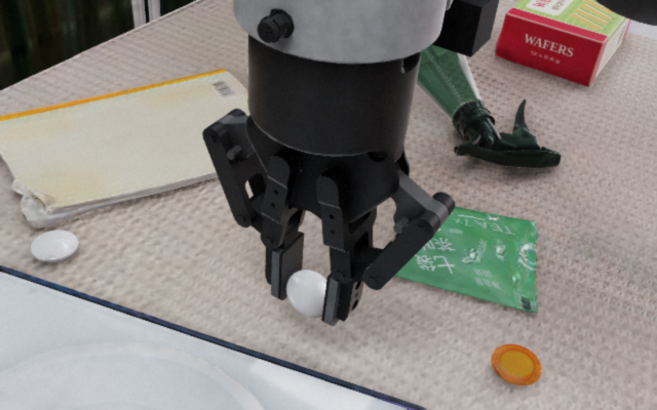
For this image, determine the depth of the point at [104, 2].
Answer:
1068 millimetres.
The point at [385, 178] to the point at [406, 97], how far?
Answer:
39 millimetres.
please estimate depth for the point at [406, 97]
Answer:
311 millimetres.
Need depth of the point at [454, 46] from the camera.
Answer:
348 millimetres.
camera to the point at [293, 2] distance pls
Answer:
265 millimetres.
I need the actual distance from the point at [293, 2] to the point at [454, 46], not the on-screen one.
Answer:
110 millimetres.
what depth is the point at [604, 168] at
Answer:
610 millimetres.
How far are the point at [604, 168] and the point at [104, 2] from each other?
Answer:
768 millimetres.
